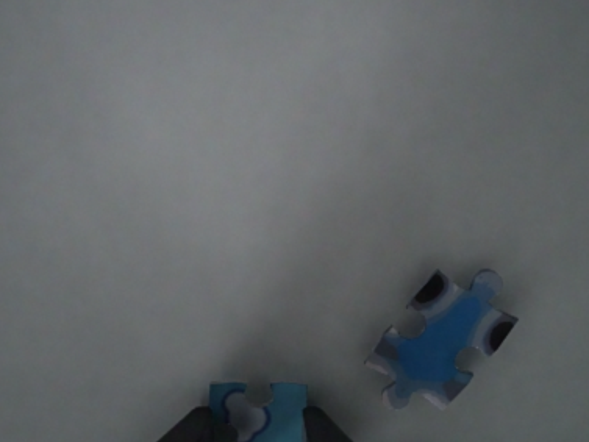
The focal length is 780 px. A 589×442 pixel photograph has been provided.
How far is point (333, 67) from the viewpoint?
0.110m

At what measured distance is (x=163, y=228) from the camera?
11.8 centimetres

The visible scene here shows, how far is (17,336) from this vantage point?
0.123m

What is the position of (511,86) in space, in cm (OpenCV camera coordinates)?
(3.1, -1.9, 11.2)

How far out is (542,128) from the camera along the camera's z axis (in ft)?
0.375

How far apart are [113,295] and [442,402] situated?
55 mm

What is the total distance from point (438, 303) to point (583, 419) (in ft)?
0.114

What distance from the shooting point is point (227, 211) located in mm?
117

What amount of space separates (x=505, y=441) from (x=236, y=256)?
0.183 ft

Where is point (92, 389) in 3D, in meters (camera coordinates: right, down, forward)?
(-0.033, 0.027, 0.127)

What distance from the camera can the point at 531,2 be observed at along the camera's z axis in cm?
10.8

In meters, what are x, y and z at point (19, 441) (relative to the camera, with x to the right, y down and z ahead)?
(-0.046, 0.037, 0.130)

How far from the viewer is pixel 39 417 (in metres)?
0.129

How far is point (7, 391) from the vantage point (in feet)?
0.416

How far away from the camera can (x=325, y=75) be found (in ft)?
0.363

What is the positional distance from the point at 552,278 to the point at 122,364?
6.9 centimetres

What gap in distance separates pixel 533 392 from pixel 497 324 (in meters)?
0.016
